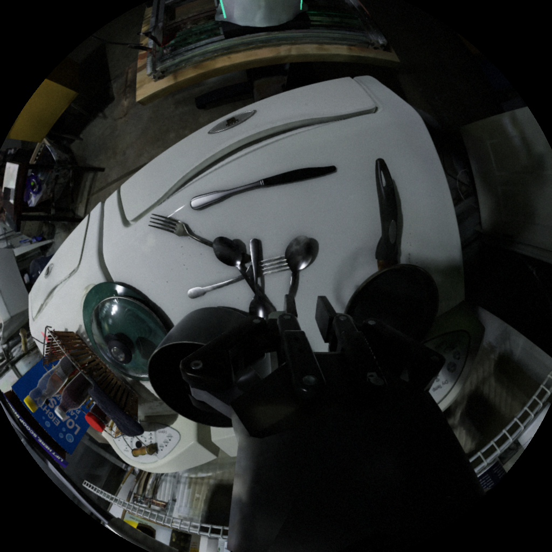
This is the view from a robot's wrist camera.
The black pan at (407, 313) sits 11.8 in from the gripper's fingertips.
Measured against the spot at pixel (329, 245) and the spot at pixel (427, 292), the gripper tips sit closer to the spot at pixel (329, 245).
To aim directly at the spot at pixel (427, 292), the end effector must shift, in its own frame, down.
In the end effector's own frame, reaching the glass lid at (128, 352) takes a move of 11.0 in to the left, 5.5 in down and 3.2 in forward.
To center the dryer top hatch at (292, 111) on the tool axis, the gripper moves 0.4 in to the right and 10.3 in up.
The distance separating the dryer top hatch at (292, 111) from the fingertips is 13.1 in.
